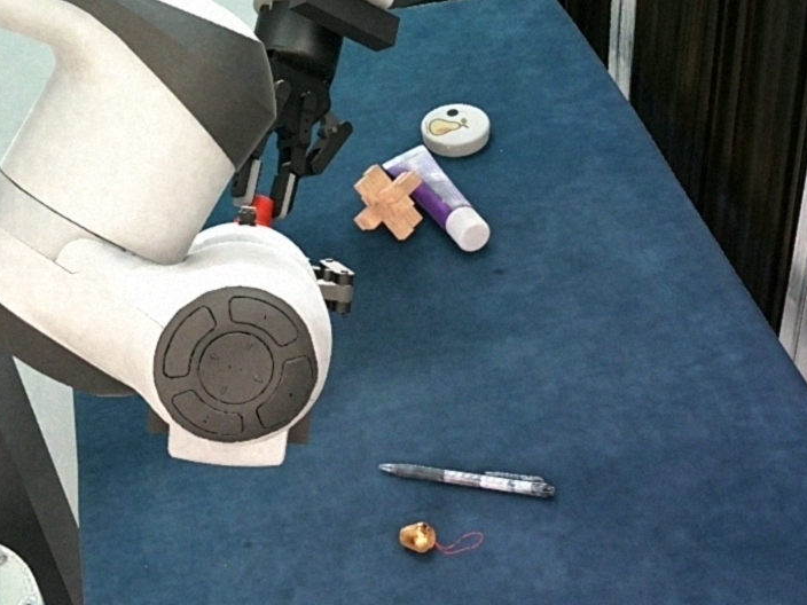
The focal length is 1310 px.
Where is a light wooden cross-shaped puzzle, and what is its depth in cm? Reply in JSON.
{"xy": [394, 199], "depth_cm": 124.1}
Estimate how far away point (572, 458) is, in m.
1.055
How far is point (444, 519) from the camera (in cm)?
102.4
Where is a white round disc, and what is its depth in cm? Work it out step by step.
Pixel: (467, 131)
Opposite edges: (422, 130), (489, 130)
Apparent span = 489 - 422 = 67 px
Actual span ≈ 7.0 cm
Depth = focal length * actual span / apparent span = 1310 * 7.0 / 67 = 136.9 cm
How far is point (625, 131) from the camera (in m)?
1.373
